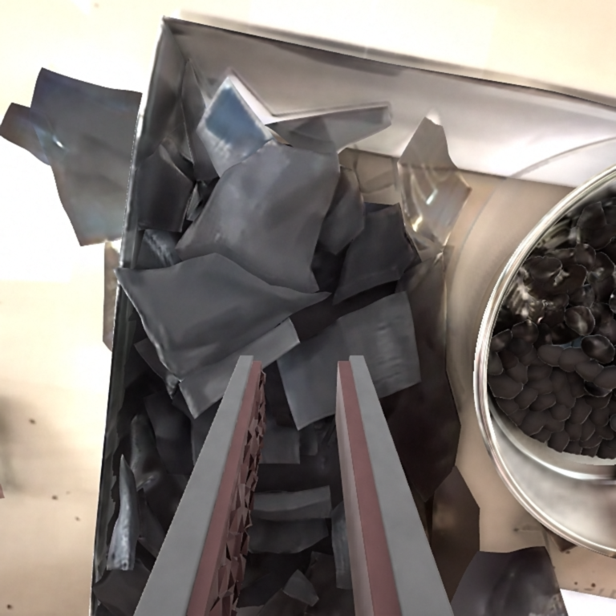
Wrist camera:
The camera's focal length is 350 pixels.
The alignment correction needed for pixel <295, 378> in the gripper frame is 4 millimeters left and 41 millimeters down.
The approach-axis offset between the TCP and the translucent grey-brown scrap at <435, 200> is 136 millimeters.
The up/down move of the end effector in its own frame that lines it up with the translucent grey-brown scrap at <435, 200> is 31 millimeters up.
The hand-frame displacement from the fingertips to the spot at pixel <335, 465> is 19 millimeters right, 119 millimeters down and 82 millimeters forward.
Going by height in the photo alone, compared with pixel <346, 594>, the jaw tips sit higher.
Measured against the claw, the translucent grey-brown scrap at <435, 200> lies right.
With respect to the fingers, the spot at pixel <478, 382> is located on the right.
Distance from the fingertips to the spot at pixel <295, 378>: 75 millimeters.
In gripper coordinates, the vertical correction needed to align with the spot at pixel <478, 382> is 45 millimeters down.
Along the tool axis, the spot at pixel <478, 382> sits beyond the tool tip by 65 millimeters.
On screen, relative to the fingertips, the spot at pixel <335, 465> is lower.
